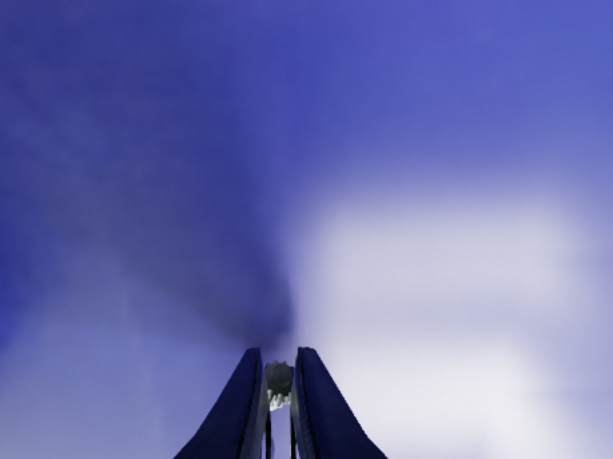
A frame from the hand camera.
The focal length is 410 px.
(1) Where along the depth axis is the point at (274, 83), counting from the camera, in cm?
Solution: 7.8 cm or so.
(2) Tell me the distance between the point at (569, 54) and the point at (274, 83). In cm, please.
Solution: Best guess: 5.6 cm.
(3) how far apart the point at (127, 131) and the point at (335, 104)
In cm, please.
Solution: Around 4.2 cm, point to point.
